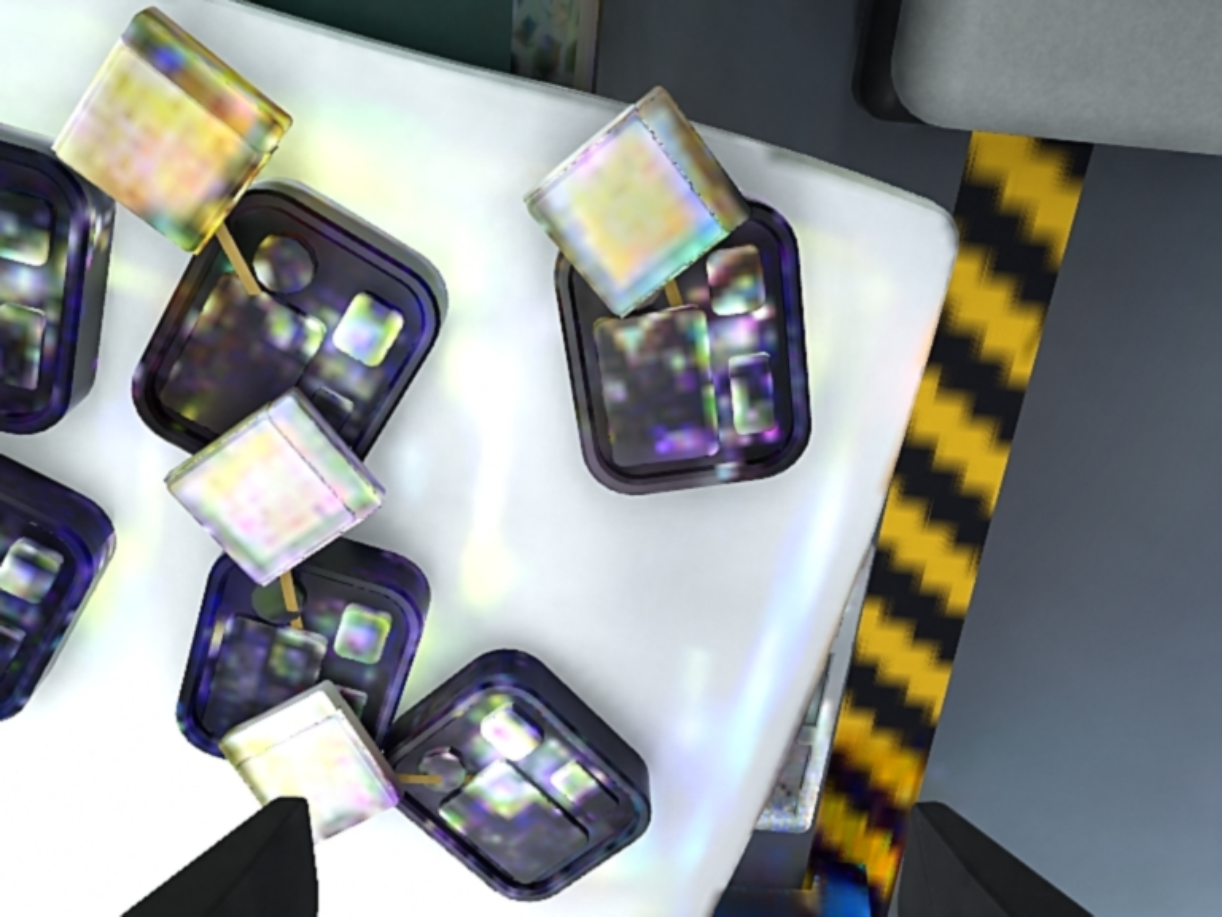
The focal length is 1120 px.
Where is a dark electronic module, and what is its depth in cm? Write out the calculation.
Location: (517, 828)
Endpoints: (272, 707), (652, 813)
Apparent span = sqrt((652 - 272)^2 + (813 - 707)^2) = 395 px
Real span ≈ 7.7 cm
Depth = focal length * real span / apparent span = 1120 * 7.7 / 395 = 21.8 cm
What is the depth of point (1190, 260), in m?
0.954
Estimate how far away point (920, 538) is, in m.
1.057
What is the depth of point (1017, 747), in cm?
115.5
